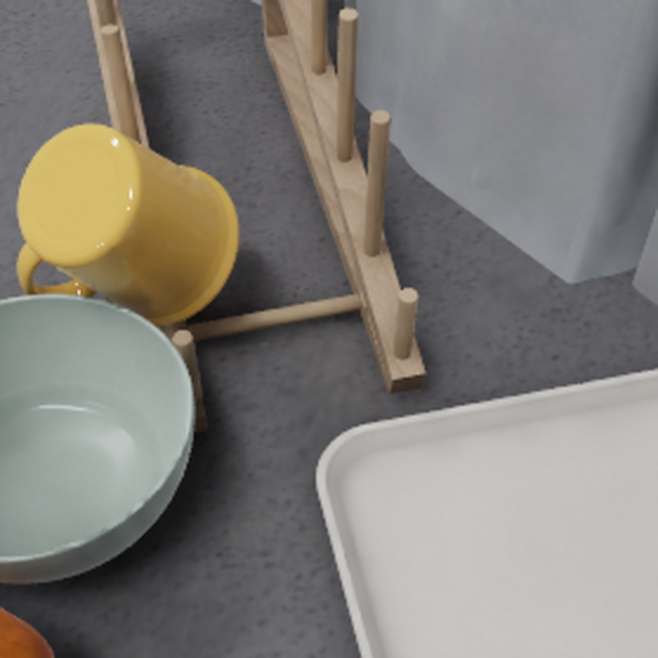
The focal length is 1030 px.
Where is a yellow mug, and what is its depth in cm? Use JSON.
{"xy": [142, 253], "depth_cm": 43.0}
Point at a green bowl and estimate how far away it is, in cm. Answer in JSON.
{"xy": [20, 484], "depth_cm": 46.6}
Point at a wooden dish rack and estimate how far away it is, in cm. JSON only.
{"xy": [387, 324], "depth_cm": 49.4}
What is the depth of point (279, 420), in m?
0.489
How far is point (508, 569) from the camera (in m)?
0.433
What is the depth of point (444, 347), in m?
0.513
